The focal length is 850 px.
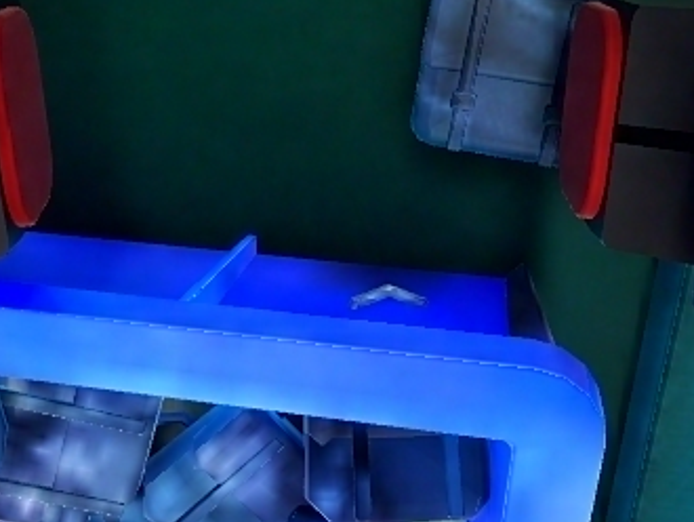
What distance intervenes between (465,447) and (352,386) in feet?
0.15

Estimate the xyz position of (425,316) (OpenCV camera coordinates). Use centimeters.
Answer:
(1.8, 1.3, 19.3)

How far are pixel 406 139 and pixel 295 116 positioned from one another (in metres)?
0.03

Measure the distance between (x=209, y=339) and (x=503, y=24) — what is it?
3.56 inches

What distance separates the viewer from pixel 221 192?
22.4 centimetres

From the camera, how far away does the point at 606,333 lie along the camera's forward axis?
22.1 cm

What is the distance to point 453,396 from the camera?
0.15 metres

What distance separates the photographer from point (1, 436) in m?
0.17

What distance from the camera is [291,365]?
151mm

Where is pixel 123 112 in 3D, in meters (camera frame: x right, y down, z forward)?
(-0.058, -0.038, 0.220)

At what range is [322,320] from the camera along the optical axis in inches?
6.18

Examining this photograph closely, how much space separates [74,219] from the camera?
0.23 meters

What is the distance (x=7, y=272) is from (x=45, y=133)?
63 millimetres

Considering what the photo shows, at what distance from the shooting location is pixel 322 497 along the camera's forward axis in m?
0.18

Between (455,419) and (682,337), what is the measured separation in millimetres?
71

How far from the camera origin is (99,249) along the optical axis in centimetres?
22.5

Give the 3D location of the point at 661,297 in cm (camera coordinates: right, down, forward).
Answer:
(7.5, 0.9, 20.5)
